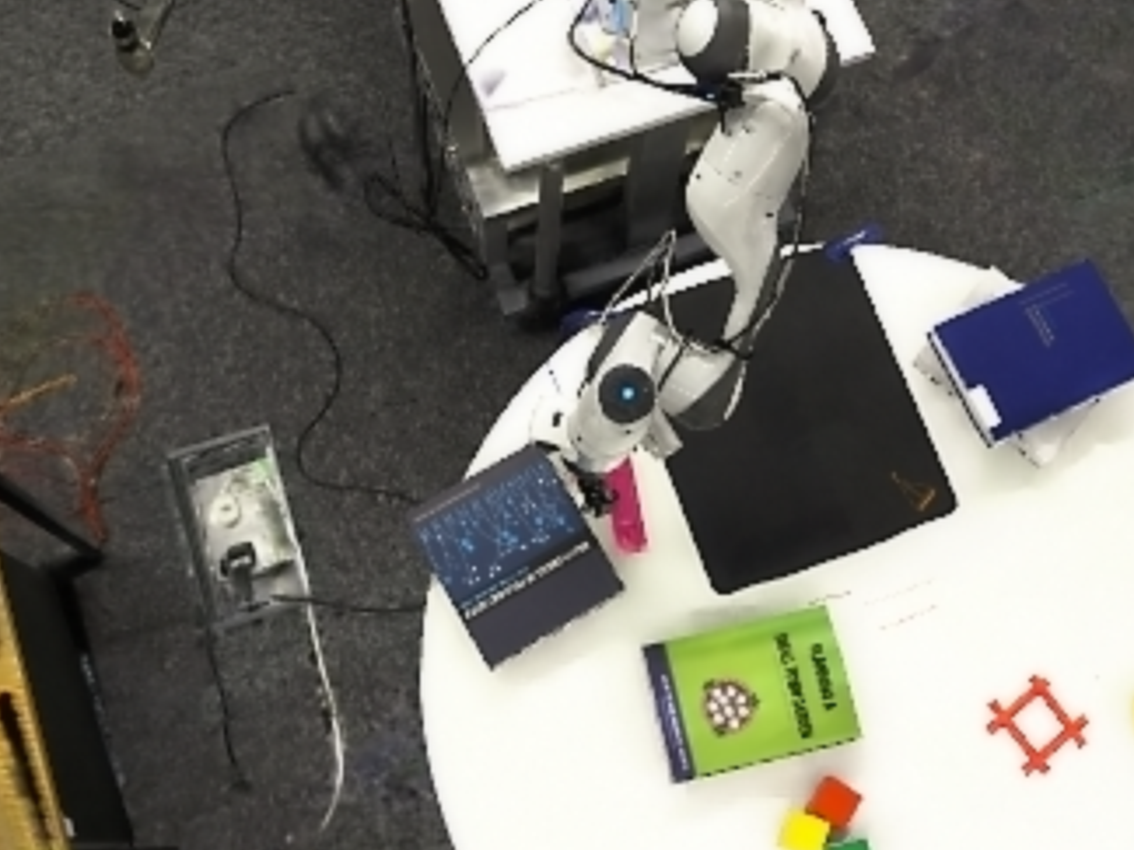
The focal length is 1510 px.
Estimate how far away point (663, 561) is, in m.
2.064
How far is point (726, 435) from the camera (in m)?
2.122
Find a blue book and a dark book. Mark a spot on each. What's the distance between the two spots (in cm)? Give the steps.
Blue book: pixel (1027, 337), depth ~ 211.5 cm
Dark book: pixel (502, 564), depth ~ 200.1 cm
Gap across the image ~ 78.5 cm
Depth gap = 211.5 - 200.1 = 11.4 cm
Total distance = sqrt(gap across the image**2 + depth gap**2) = sqrt(78.5**2 + 11.4**2) = 79.3 cm
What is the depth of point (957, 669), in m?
2.044
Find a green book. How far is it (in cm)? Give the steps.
Location: (782, 659)
Edge pixels: (654, 715), (846, 670)
Apparent span = sqrt((846 - 654)**2 + (715 - 670)**2) = 197 px
Actual span ~ 25.8 cm
Distance from the camera = focal length * actual span / apparent span = 1510 * 25.8 / 197 = 197.8 cm
